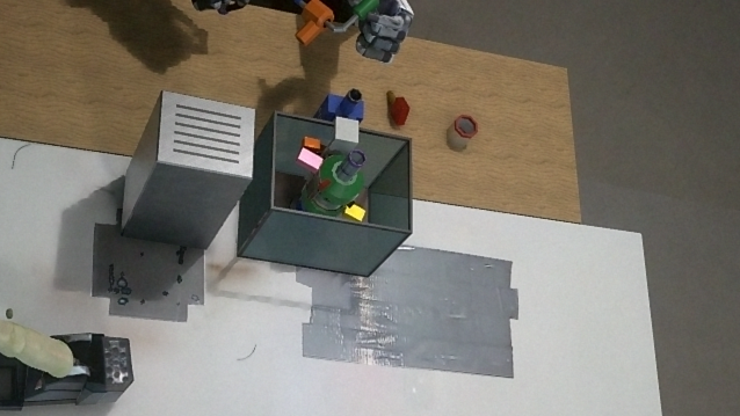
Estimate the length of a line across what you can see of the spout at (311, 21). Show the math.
Actual size ≈ 5.7 cm
Edges: (295, 38), (326, 7)
Size in the image = √((326 − 295)² + (38 − 7)²) = 44 px
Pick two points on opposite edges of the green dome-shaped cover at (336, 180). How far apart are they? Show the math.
Actual size ≈ 6.1 cm
Edges: (320, 166), (356, 197)
Size in the image = √((356 − 320)² + (197 − 166)²) = 48 px
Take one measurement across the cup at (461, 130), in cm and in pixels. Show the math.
Actual size ≈ 5.0 cm
Edges: (450, 143), (473, 119)
Size in the image = √((473 − 450)² + (143 − 119)²) = 33 px
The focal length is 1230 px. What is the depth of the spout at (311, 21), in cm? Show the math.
Distance from the camera = focal length × actual size / size in the image = 1230 × 5.7 / 44 = 159.3 cm
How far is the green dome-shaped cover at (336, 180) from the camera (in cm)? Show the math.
Distance from the camera = focal length × actual size / size in the image = 1230 × 6.1 / 48 = 156.3 cm
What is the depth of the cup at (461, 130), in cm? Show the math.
Distance from the camera = focal length × actual size / size in the image = 1230 × 5.0 / 33 = 186.4 cm
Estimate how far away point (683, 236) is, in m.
3.00
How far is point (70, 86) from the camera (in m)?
1.68
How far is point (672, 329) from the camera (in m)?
2.89
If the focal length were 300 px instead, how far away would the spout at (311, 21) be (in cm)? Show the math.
Distance from the camera = focal length × actual size / size in the image = 300 × 5.7 / 44 = 38.9 cm
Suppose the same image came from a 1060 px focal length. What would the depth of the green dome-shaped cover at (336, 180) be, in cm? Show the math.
Distance from the camera = focal length × actual size / size in the image = 1060 × 6.1 / 48 = 134.7 cm
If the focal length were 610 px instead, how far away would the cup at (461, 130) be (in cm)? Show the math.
Distance from the camera = focal length × actual size / size in the image = 610 × 5.0 / 33 = 92.4 cm
